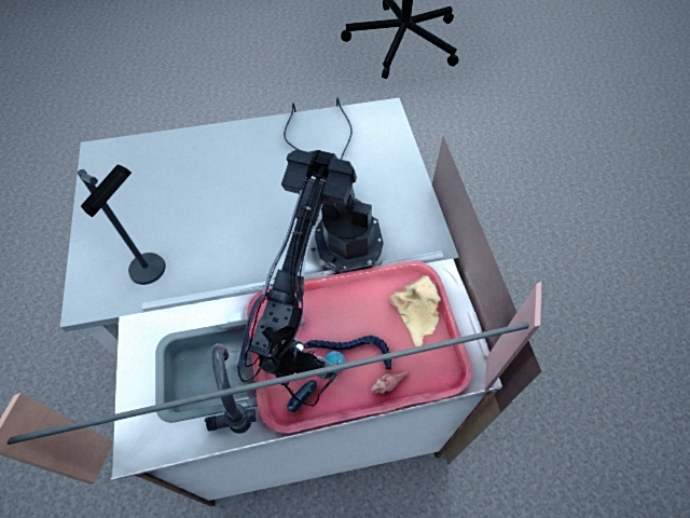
Q1. Where along the depth axis is the dark blue twisted cord at (371, 340), counting from the camera? I need it in meters. Just the number.
A1. 0.979

Q2. The yellow cloth at (418, 315): more than 1.4 m from the lens or not? Answer yes or no.
A2. no

Q3. The yellow cloth at (418, 315) is how far from the dark blue twisted cord at (371, 340)? I need it in meters. Just the number.
A3. 0.115

Q4. Tell which is farther away: the spot at pixel (196, 489) or the spot at pixel (372, 270).
A4. spot at pixel (196, 489)

Q5. distance from camera to the spot at pixel (265, 466)? I need it in meters. Just the number.
A5. 1.187

Q6. For the log: distance between the spot at pixel (149, 329) and the spot at pixel (372, 270)? I need it in meters. Just the number.
A6. 0.477

